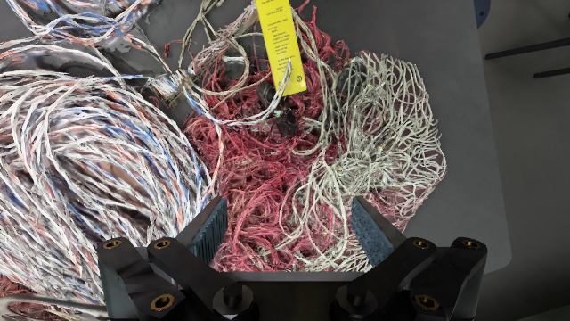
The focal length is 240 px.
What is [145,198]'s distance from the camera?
11.46 inches

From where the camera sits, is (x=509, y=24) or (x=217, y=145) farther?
(x=509, y=24)

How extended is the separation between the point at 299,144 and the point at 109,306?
9.03 inches

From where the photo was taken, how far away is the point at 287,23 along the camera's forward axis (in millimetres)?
233

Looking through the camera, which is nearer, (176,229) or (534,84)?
(176,229)

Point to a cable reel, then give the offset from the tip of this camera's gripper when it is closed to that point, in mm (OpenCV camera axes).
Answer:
[91,308], offset (-192, 112, 55)

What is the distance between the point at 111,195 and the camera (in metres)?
0.292

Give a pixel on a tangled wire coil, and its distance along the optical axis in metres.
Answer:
[93, 10], 0.257 metres

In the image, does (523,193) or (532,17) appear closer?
(532,17)

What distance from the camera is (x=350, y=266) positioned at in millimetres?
331

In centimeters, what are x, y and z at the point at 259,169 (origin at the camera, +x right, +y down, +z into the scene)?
(-3.1, 1.1, 29.2)

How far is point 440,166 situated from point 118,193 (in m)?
0.405

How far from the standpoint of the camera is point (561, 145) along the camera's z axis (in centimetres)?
111.1

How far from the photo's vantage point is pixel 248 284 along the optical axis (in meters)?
0.082

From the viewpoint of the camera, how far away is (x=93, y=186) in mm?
289

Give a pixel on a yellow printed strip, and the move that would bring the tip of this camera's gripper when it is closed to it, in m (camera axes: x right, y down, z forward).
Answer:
[284,30], offset (-0.003, -0.159, 0.055)

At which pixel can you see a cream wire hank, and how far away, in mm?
(411,168), 310 mm

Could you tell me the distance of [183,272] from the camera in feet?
0.265

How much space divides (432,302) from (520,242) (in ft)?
5.675

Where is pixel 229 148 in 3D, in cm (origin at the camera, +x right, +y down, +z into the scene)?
(-6.5, -1.4, 28.2)

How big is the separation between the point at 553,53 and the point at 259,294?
152.1 cm
